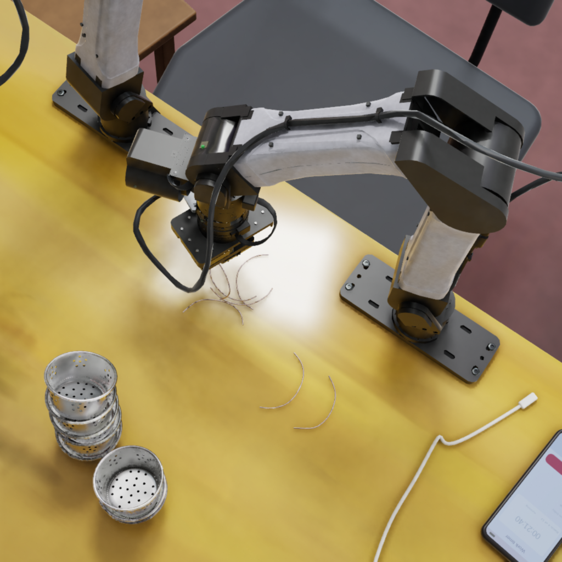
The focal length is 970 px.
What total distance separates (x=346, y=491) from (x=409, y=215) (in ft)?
1.973

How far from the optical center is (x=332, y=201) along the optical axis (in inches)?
62.78

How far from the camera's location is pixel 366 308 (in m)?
1.197

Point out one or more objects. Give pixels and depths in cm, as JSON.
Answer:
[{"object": "steel strainer cup", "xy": [69, 385], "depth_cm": 104.4}, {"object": "white charging cable", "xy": [526, 401], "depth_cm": 117.0}]

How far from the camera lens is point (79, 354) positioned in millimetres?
1039

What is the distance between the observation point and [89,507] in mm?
1098

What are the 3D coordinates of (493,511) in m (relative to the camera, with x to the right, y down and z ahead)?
(0.245, 0.267, 1.124)

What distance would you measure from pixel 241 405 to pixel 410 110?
485 mm

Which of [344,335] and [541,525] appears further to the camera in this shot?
[344,335]

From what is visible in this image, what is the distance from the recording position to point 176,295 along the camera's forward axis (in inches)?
47.20

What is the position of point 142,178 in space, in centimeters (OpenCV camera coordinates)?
(-14.3, -10.6, 100.3)

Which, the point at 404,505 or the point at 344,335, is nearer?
the point at 404,505

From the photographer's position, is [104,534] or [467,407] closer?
[104,534]

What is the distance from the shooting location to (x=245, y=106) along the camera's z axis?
92.3 centimetres

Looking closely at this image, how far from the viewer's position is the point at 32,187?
4.071 ft

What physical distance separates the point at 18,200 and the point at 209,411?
367 mm

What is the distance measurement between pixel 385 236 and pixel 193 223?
552mm

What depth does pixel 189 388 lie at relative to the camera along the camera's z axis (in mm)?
1156
